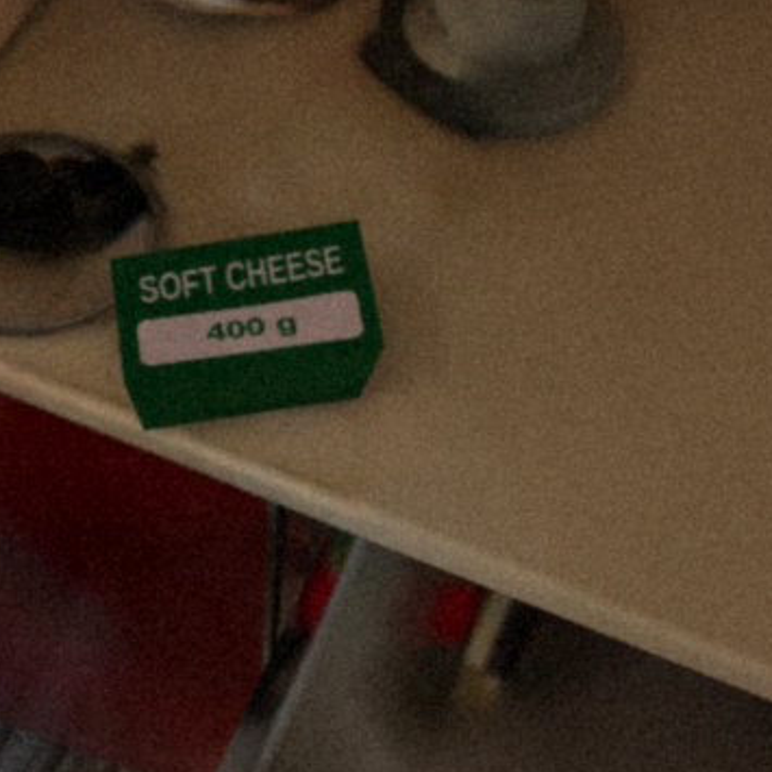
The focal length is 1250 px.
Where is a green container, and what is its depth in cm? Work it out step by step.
Position in the image: (303, 314)
Opposite edges: (119, 346), (376, 305)
Apparent size = sqrt((376 - 119)**2 + (346 - 305)**2) = 260 px
Physical size ~ 14.3 cm
Depth = focal length * physical size / apparent size = 1250 * 14.3 / 260 = 68.8 cm
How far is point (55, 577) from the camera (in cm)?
100.6
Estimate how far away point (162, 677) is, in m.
1.12
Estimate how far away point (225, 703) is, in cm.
111.9
